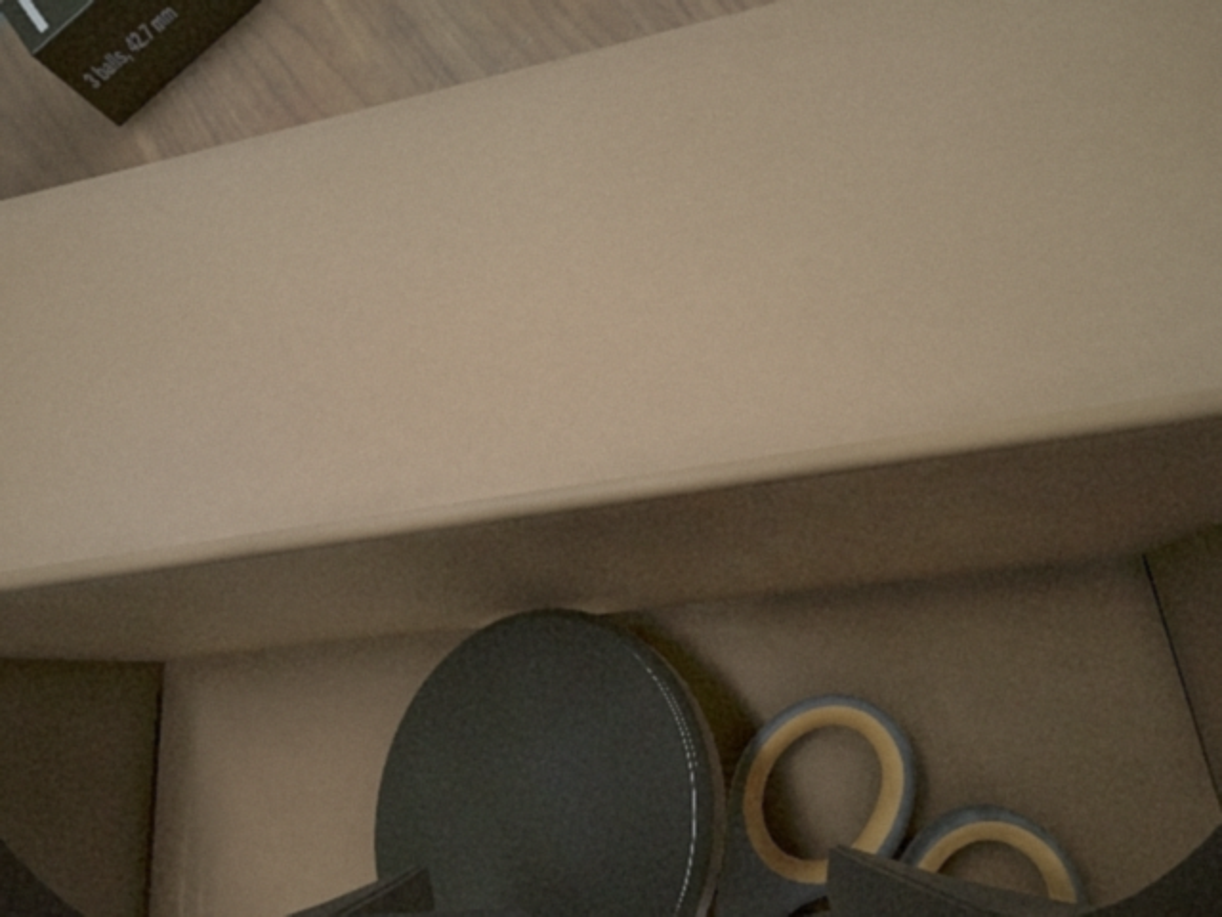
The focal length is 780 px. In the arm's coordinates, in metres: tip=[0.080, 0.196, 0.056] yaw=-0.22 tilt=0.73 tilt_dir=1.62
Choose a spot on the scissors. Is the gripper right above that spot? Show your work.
Scissors: pixel (753, 887)
Going straight down, the gripper lands at: (645, 859)
Offset right in the image ≈ 0.017 m
Offset up in the image ≈ -0.014 m
Image right, in the arm's axes = (cos(yaw), sin(yaw)) = (cos(-0.22), sin(-0.22)) = (0.976, -0.218)
Image up, in the arm's axes = (-sin(yaw), cos(yaw)) = (0.218, 0.976)
Move = offset right × image right + offset up × image up = 0.017 × (0.976, -0.218) + (-0.014) × (0.218, 0.976) = (0.014, -0.017) m
New position = tip + move = (0.080, 0.196) + (0.014, -0.017) = (0.094, 0.179) m
Distance to move = √(0.014² + (-0.017)²) = 0.022 m
Lined up (within 0.02 m)? 0.022 ≥ 0.02, so no
